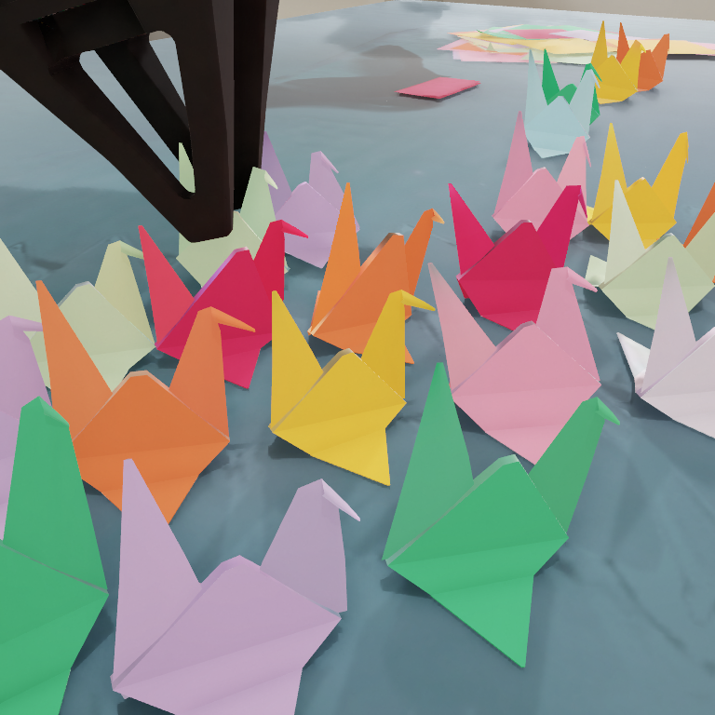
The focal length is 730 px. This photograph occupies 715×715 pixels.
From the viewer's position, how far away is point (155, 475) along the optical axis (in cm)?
16.1

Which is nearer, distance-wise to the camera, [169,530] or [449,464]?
[169,530]

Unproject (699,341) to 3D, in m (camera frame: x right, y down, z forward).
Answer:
(0.084, -0.004, 0.179)

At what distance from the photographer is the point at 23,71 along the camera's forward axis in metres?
0.188

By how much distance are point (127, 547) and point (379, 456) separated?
0.081m

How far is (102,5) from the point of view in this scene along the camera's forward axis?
179 mm

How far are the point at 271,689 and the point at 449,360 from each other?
83mm

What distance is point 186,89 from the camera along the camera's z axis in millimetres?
188

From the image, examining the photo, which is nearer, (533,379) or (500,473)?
(500,473)

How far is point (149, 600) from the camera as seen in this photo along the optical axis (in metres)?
0.104

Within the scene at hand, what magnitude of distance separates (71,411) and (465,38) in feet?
2.347

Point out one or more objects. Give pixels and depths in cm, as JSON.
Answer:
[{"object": "lilac crane", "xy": [246, 612], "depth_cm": 11.4}, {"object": "green crane", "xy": [461, 556], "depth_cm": 13.6}, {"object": "yellow crane", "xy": [337, 431], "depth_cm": 17.4}, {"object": "orange crane", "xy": [186, 423], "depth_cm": 15.9}, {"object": "red crane", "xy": [525, 255], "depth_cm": 22.6}, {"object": "yellow square", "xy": [582, 46], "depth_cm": 70.9}]

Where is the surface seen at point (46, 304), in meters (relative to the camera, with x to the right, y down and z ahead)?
(-0.058, -0.010, 0.136)

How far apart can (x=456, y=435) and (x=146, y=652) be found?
0.058 metres

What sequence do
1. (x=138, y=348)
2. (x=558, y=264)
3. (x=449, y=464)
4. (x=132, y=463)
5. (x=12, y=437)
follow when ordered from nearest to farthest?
(x=132, y=463), (x=449, y=464), (x=12, y=437), (x=138, y=348), (x=558, y=264)

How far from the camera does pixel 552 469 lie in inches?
5.10

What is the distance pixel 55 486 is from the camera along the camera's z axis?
10.8 cm

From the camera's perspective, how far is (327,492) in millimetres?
108
